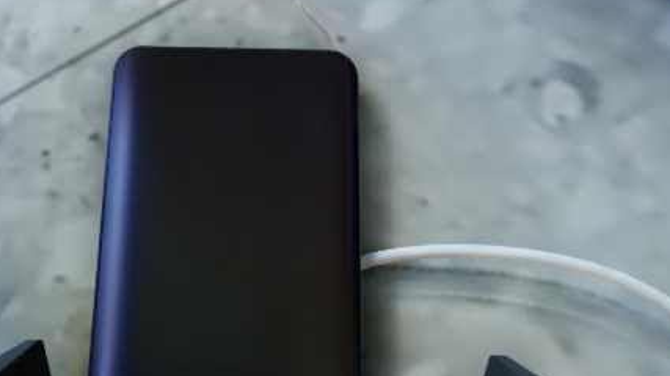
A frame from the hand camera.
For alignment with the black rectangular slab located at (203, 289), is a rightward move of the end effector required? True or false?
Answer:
False.
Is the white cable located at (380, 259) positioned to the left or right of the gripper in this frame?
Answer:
Right.
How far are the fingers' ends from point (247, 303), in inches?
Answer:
0.8in.
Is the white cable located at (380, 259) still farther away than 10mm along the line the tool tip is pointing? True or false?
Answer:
True.
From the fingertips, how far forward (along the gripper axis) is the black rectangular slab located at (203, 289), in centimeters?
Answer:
2.2cm.
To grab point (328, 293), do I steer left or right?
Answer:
Right.
